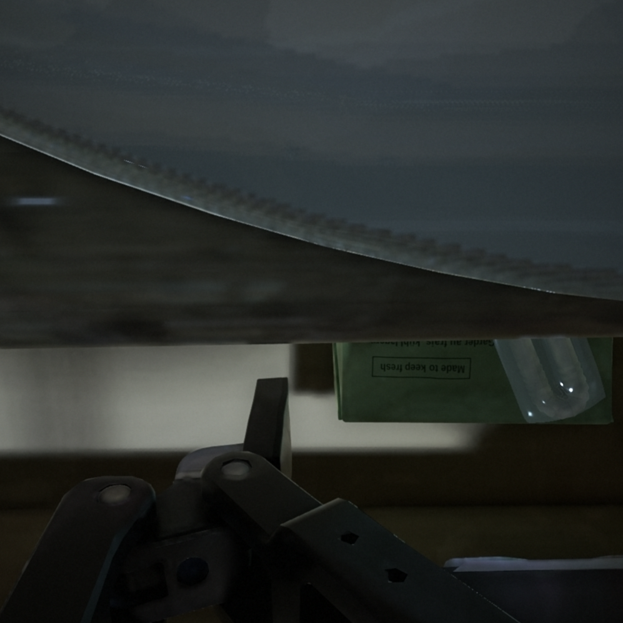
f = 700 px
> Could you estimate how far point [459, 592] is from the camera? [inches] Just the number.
3.1
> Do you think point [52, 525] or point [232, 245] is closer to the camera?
point [232, 245]
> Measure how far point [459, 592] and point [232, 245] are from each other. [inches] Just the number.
1.9
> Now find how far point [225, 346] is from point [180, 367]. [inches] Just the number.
0.6
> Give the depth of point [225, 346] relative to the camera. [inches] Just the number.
7.7
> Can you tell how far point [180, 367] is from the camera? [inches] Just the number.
7.8
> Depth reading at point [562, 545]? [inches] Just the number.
6.9
